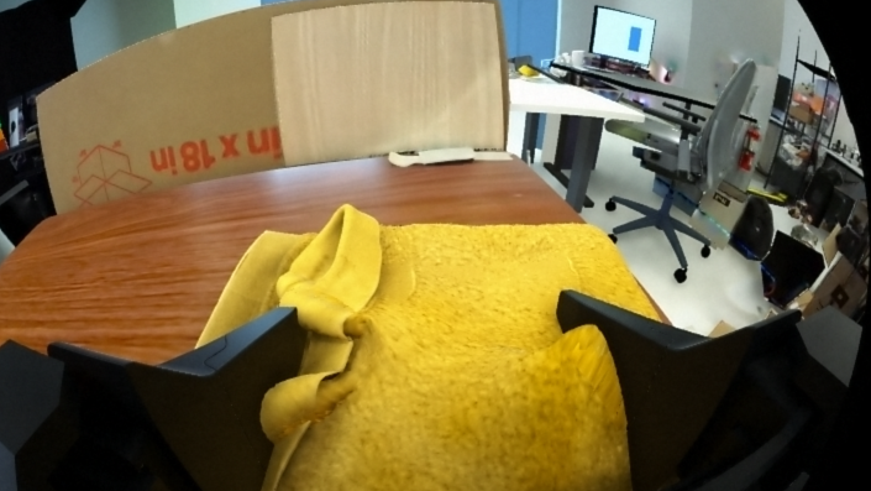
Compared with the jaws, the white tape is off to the right.
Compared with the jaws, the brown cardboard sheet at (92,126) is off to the left.
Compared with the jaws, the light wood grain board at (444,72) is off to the right.
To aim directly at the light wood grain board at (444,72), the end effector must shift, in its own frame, up.
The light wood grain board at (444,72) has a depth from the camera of 28.3cm.
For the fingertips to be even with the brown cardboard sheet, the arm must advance 19.3cm.
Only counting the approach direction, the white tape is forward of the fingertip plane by 19.6cm.
